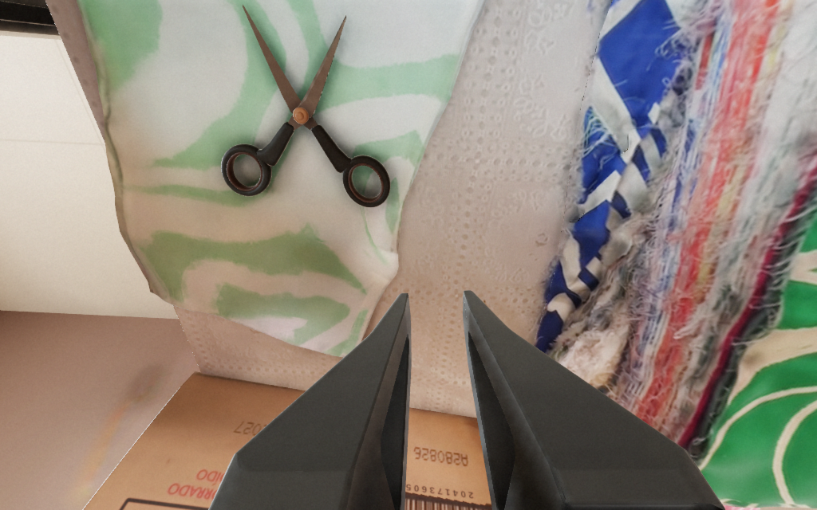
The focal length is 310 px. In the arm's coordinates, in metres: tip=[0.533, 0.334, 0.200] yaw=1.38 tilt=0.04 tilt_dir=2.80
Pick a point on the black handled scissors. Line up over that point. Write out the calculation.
Black handled scissors: at (301, 109)
Spot straight below the gripper: (427, 187)
Offset right in the image ≈ -0.076 m
Offset up in the image ≈ 0.060 m
Image right, in the arm's axes = (cos(yaw), sin(yaw)) = (cos(1.38), sin(1.38)) = (0.190, 0.982)
Image up, in the arm's axes = (-sin(yaw), cos(yaw)) = (-0.982, 0.190)
Move = offset right * image right + offset up * image up = -0.076 * (0.190, 0.982) + 0.060 * (-0.982, 0.190) = (-0.073, -0.063) m
Target = tip + move = (0.533, 0.334) + (-0.073, -0.063) = (0.460, 0.271) m
Length of the move = sqrt((-0.073)^2 + (-0.063)^2) = 0.096 m
Lined up already (within 0.02 m)? 0.096 >= 0.02, so no
